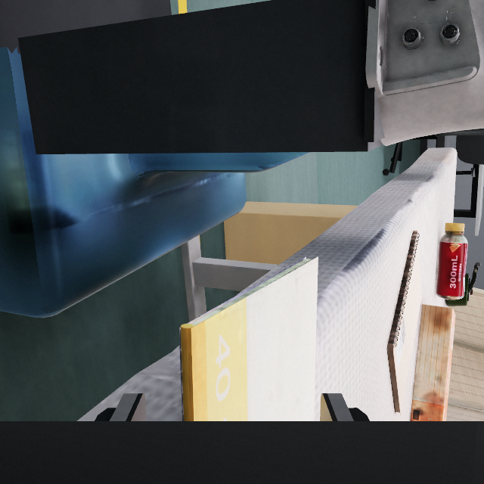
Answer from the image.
1. pixel (234, 35) less than 20 centimeters from the end effector fingertips
(yes/no)
no
2. Lateral shift needed to align the end effector with pixel (243, 349)? Tell me briefly.
0.4 centimeters right or so.
3. Estimate the distance between the fingertips and pixel (473, 51). Tell me briefly.
About 37.6 centimeters.
4. How far does the arm still need to advance before the fingertips are even with pixel (243, 349)? Tell me briefly.
5.9 centimeters ahead.
